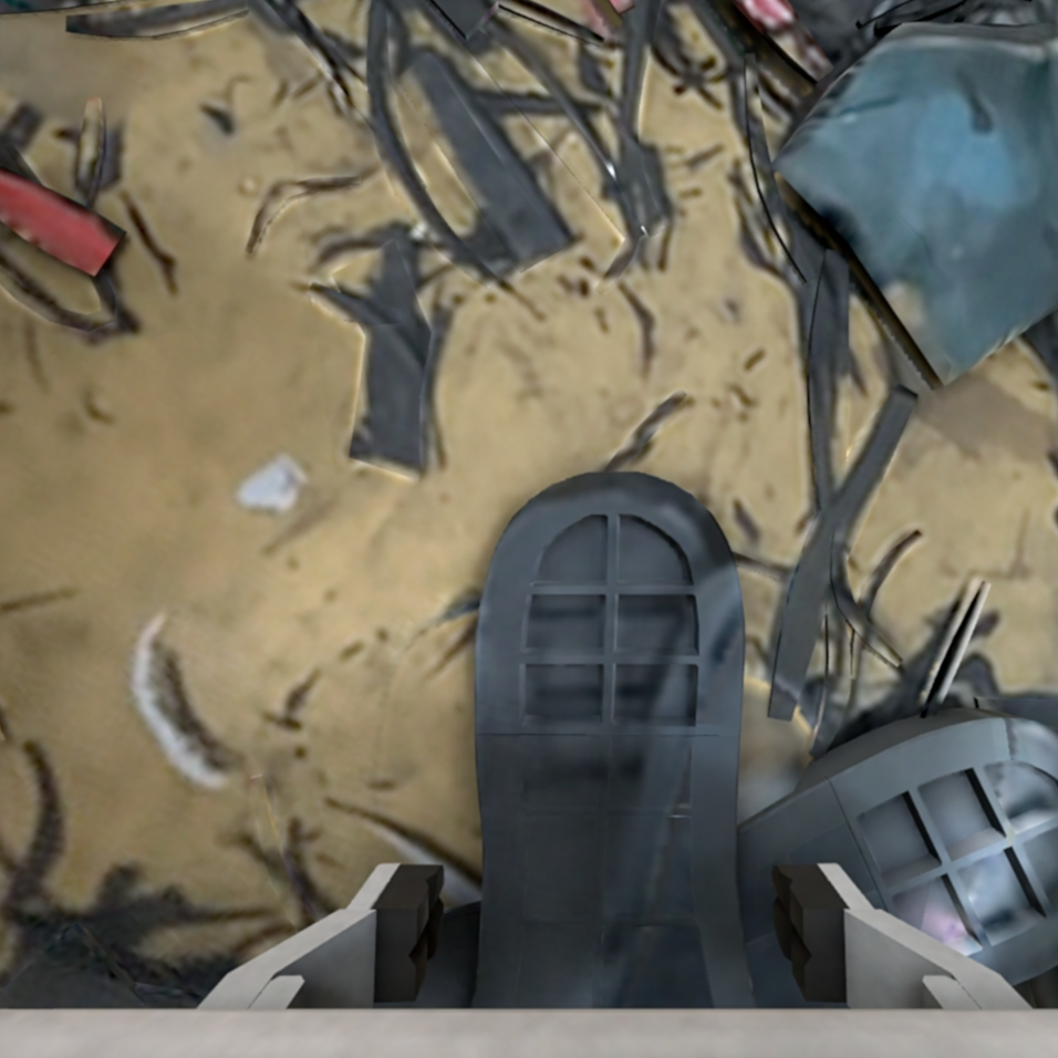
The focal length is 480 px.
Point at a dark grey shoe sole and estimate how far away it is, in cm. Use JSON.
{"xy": [621, 871], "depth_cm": 12.6}
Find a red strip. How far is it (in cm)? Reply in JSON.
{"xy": [85, 238], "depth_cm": 13.4}
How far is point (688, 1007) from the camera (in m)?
0.127
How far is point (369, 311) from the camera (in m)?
0.140
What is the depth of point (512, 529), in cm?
12.6
